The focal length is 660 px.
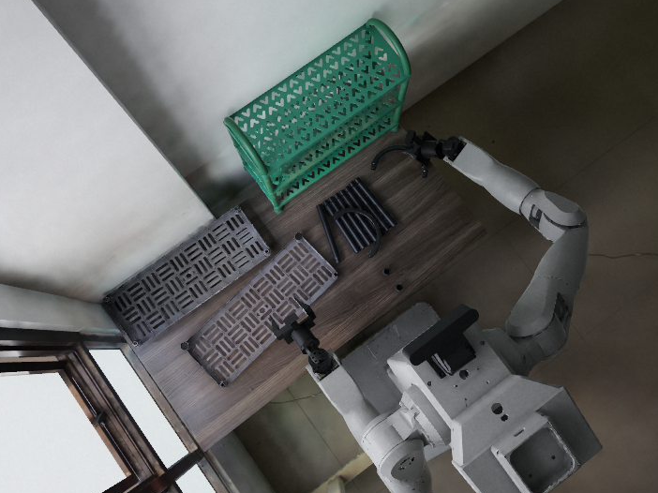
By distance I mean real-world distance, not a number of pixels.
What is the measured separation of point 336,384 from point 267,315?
1.470ft

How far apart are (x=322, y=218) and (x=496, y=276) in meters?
1.108

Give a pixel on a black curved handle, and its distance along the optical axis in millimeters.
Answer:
(361, 212), 2229 millimeters

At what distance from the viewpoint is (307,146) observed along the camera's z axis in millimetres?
1854

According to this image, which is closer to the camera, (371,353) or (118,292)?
(118,292)

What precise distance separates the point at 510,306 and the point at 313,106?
144.2 centimetres

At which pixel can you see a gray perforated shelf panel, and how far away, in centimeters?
(266, 267), 223.9 centimeters

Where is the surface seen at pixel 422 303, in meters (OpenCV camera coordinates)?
(0.385, 0.234, 2.725)

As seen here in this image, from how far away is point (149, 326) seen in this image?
216.6 centimetres

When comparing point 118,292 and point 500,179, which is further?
point 118,292

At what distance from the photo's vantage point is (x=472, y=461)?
132.7 cm

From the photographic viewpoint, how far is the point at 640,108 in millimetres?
3126

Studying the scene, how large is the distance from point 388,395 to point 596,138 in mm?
1564

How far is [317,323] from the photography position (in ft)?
7.268

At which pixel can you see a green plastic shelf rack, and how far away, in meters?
(315, 141), 1.862 meters

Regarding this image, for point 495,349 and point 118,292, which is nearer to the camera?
point 495,349

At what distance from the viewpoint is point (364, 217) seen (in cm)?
225.1

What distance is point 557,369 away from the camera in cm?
293.8

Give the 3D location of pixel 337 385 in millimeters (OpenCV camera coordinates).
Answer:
(25, 395, 1867)

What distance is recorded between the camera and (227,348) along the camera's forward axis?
86.60 inches
